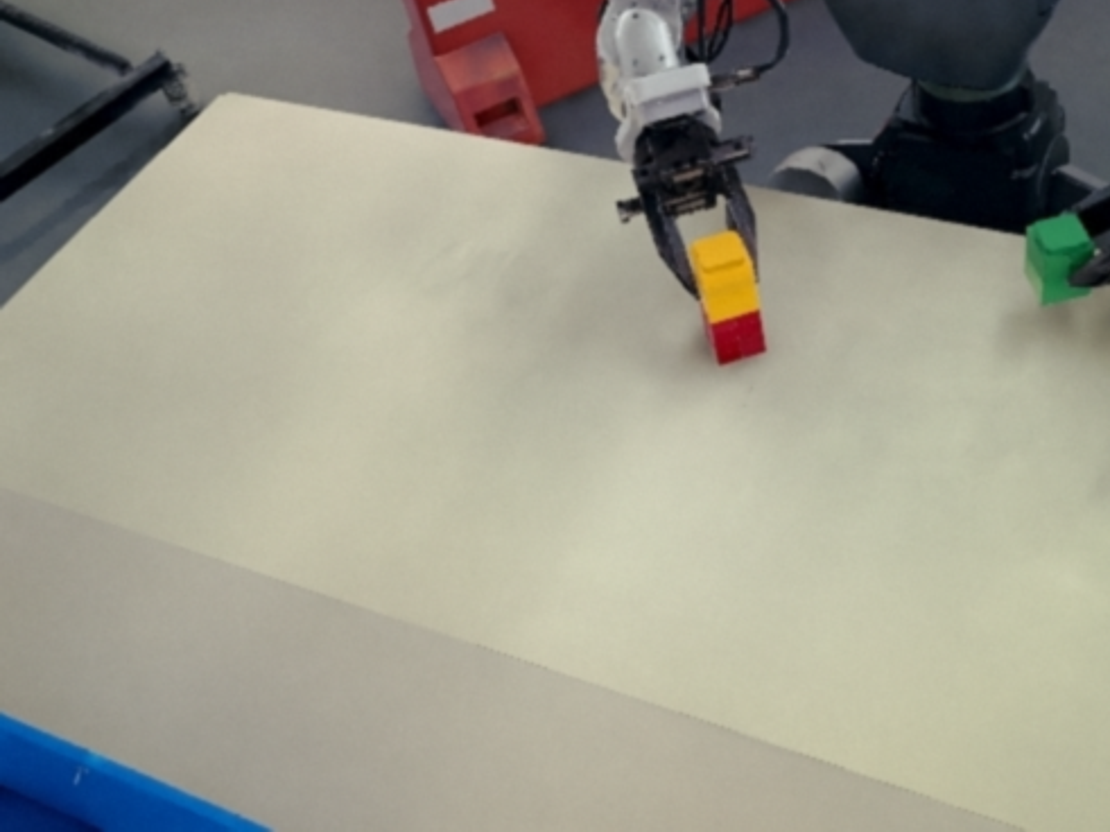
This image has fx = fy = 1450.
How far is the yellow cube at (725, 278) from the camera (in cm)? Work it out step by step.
Actual span ~ 5.2 cm
Edge pixels: (713, 235), (736, 316)
Apparent span = sqrt((736 - 713)**2 + (316 - 235)**2) = 84 px
Distance from the camera = focal length * actual span / apparent span = 1450 * 5.2 / 84 = 89.8 cm
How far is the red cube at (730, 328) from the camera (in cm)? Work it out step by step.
Actual span ~ 3.6 cm
Edge pixels: (705, 334), (761, 323)
Apparent span = sqrt((761 - 705)**2 + (334 - 323)**2) = 57 px
Distance from the camera = focal length * actual span / apparent span = 1450 * 3.6 / 57 = 91.6 cm
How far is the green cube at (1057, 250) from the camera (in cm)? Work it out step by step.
Actual span ~ 5.1 cm
Edge pixels: (1050, 219), (1069, 299)
Apparent span = sqrt((1069 - 1050)**2 + (299 - 219)**2) = 82 px
Distance from the camera = focal length * actual span / apparent span = 1450 * 5.1 / 82 = 90.2 cm
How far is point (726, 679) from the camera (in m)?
0.764
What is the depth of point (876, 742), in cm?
72.8
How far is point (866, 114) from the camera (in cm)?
232.5
